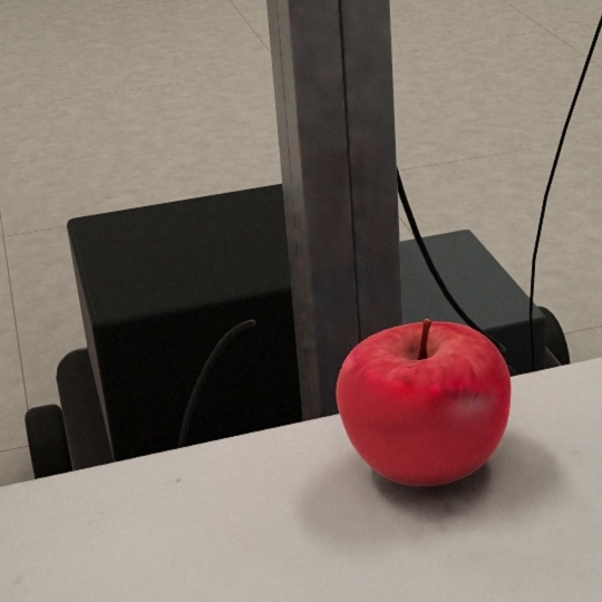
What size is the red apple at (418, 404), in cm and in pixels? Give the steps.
Physical span ≈ 7.5 cm
Opposite edges: (343, 424), (510, 382)
Span in pixels = √((510 - 343)² + (424 - 382)²) = 172 px
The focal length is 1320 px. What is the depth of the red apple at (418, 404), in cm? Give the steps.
Depth = focal length × physical span / span in pixels = 1320 × 7.5 / 172 = 57.6 cm
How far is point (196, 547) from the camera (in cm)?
55.9
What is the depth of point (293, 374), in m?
1.308
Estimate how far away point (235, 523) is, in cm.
57.3
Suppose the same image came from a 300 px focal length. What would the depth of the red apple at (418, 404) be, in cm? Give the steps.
Depth = focal length × physical span / span in pixels = 300 × 7.5 / 172 = 13.1 cm
